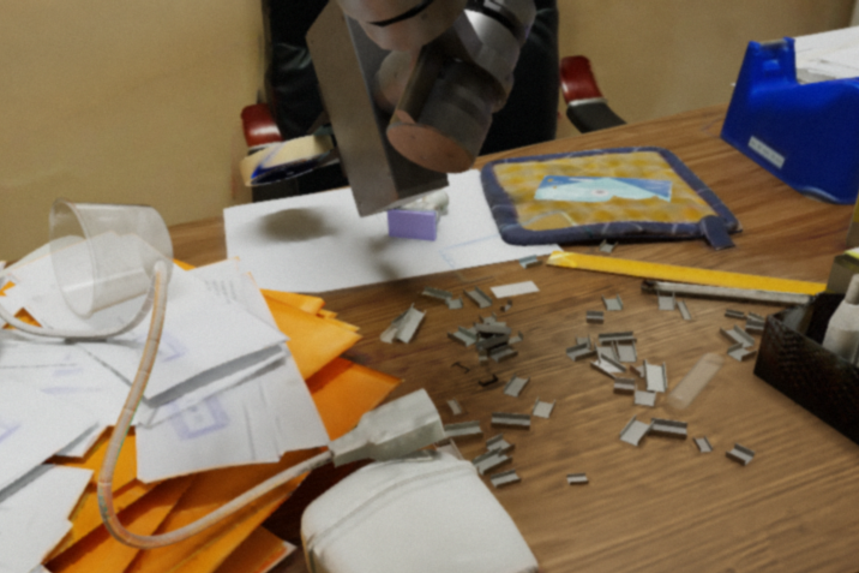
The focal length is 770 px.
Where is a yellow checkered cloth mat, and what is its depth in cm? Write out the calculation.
Position in the image: (691, 212)
Opposite edges: (484, 193), (720, 199)
Size in pixels = √((720 − 484)² + (199 − 193)²) = 236 px
Actual size ≈ 21.5 cm
Depth = focal length × actual size / size in pixels = 770 × 21.5 / 236 = 70.1 cm
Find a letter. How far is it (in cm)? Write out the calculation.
Position in the image: (270, 409)
Opposite edges: (136, 474), (309, 391)
Size in pixels = √((309 − 136)² + (474 − 391)²) = 192 px
Actual size ≈ 10.5 cm
Depth = focal length × actual size / size in pixels = 770 × 10.5 / 192 = 42.1 cm
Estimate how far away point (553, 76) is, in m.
1.325
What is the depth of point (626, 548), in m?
0.397
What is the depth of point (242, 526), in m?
0.383
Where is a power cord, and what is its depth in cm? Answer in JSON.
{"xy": [395, 430], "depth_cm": 39.2}
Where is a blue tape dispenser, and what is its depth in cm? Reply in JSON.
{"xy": [832, 163], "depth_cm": 68.3}
